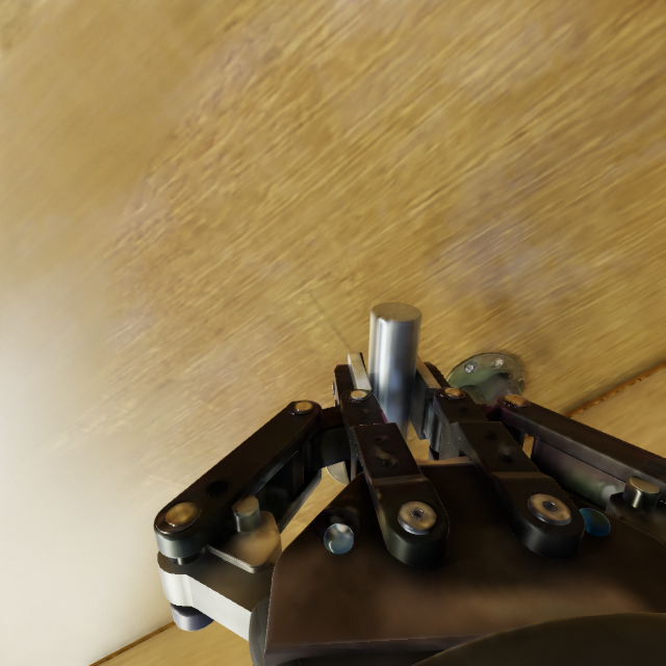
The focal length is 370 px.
Of the two, the point at (621,357) and the point at (355,391), which one is farther back?
The point at (621,357).
How far is the point at (102,142) from the point at (323,570), in cm?
About 16.9 centimeters.
Give the depth of the point at (307,179) relative to the camera. Measure in cm.
About 16.0 centimeters.
